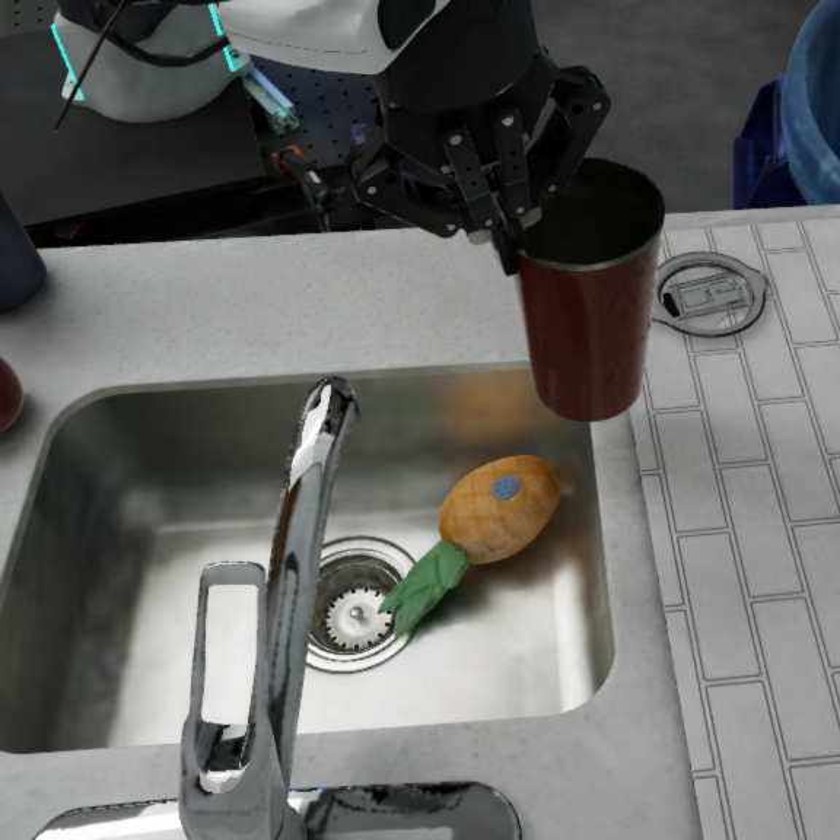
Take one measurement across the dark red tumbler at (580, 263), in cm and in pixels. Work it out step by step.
Actual span ≈ 15.6 cm
Opposite edges: (560, 416), (594, 157)
Apparent span = sqrt((594 - 560)^2 + (416 - 157)^2) = 261 px
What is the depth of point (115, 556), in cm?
78.9
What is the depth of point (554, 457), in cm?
82.5
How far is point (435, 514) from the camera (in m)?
0.822
